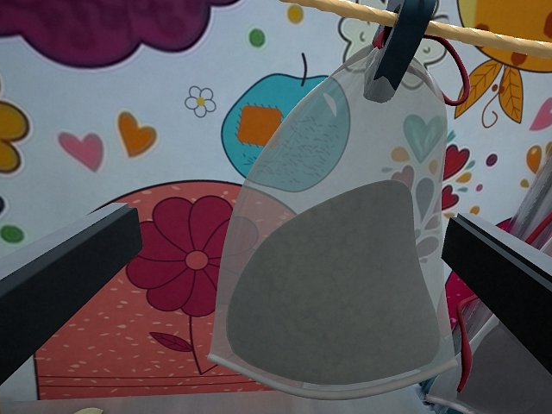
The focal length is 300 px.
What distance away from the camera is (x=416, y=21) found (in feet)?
0.263

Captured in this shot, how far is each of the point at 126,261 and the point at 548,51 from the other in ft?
0.430

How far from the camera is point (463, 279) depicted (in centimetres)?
6.8

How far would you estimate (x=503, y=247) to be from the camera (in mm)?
59

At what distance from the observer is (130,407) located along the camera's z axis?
0.387 metres

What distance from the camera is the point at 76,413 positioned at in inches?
14.07

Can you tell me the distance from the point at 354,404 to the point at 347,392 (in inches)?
16.18

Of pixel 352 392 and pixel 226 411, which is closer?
pixel 352 392

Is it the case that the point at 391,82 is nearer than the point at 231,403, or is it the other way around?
the point at 391,82

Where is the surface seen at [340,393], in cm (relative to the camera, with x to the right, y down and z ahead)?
(2.6, 7.4, 11.7)

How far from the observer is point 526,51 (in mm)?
84

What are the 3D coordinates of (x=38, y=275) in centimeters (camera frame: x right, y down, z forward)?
(-3.8, 1.1, 5.0)

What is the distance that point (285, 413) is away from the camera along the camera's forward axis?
41.5 cm

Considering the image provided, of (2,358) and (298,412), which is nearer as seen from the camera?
(2,358)

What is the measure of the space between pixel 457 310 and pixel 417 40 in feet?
0.350

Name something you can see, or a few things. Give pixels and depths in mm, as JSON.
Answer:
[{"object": "gray fabric pouch", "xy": [329, 228], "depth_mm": 105}]

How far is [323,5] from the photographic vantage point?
88 millimetres
